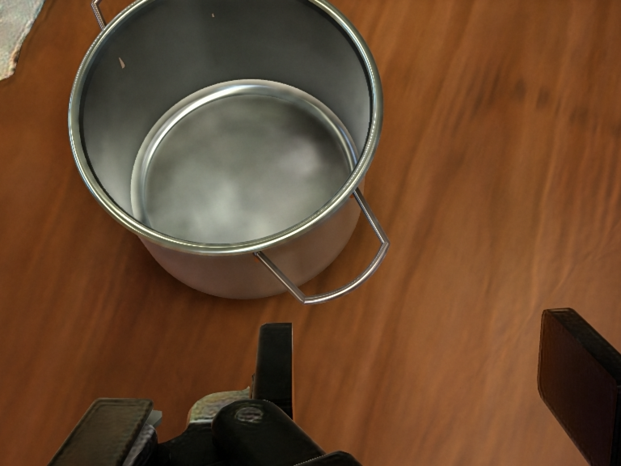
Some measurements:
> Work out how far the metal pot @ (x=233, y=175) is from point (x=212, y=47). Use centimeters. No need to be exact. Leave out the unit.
5
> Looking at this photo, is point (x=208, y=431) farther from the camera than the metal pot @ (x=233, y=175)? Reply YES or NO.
NO
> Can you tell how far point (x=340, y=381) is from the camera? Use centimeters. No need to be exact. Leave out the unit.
26
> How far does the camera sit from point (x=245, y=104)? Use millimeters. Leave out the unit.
294
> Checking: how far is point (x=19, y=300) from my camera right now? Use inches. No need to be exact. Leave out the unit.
11
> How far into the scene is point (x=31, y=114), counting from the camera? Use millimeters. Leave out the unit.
297
